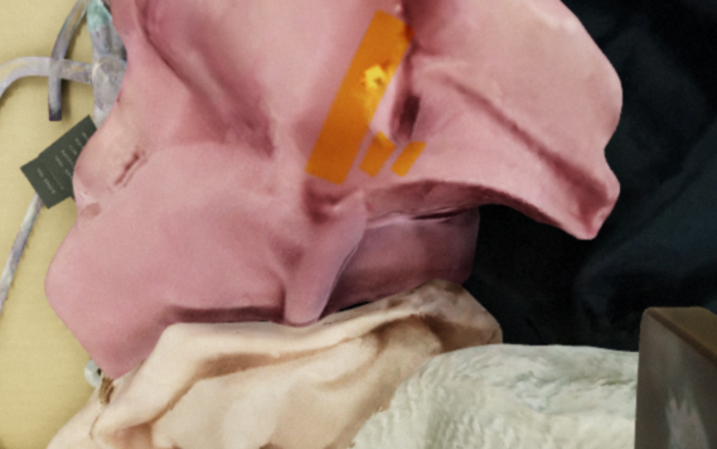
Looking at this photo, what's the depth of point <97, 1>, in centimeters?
31.1 centimeters

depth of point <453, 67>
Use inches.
9.0 inches

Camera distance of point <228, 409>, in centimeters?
27.0 centimeters

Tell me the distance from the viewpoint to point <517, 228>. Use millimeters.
297 millimeters

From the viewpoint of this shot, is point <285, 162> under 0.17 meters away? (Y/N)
N

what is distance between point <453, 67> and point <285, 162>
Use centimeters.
5.7 centimeters

